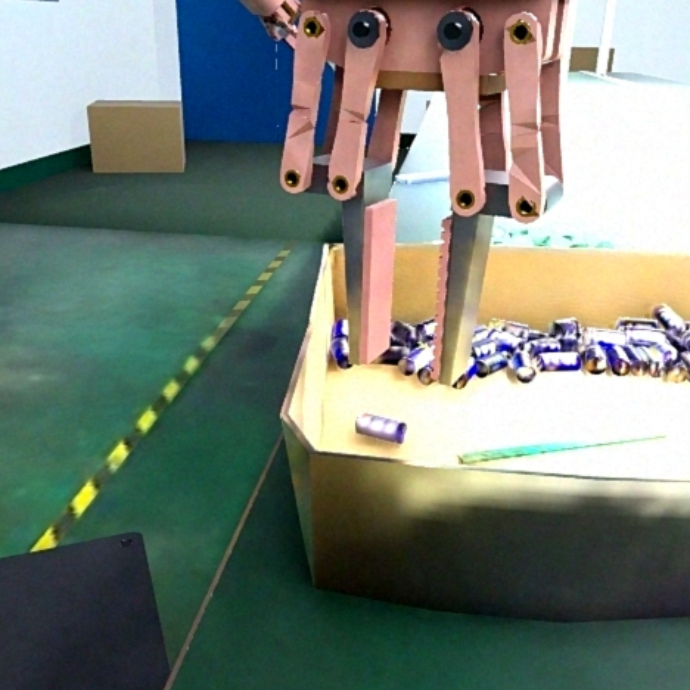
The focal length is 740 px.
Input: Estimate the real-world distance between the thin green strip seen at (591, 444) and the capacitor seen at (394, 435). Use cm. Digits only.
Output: 7.2
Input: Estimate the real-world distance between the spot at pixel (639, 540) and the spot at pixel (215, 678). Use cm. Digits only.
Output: 10.6
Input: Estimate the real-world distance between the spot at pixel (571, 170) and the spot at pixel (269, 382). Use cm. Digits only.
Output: 119.4
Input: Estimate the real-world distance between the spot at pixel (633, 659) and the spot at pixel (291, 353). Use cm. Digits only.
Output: 192.9
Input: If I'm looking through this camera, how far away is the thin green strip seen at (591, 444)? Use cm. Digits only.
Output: 26.9
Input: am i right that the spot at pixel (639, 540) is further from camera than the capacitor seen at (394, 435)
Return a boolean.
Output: False
